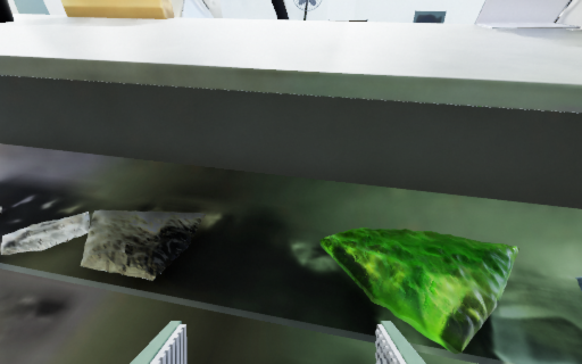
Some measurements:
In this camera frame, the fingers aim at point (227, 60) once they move up.
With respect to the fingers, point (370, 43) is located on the right.
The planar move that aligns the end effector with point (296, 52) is 0.9 centimeters right and 19.1 centimeters up.
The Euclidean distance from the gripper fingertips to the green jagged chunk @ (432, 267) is 24.5 centimeters.
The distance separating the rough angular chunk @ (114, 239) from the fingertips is 41.5 centimeters.
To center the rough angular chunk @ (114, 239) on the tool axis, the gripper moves 28.1 centimeters left and 2.1 centimeters down.
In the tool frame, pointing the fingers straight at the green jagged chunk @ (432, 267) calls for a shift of 16.8 centimeters right and 2.5 centimeters down.
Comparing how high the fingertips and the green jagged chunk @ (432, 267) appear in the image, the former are lower.
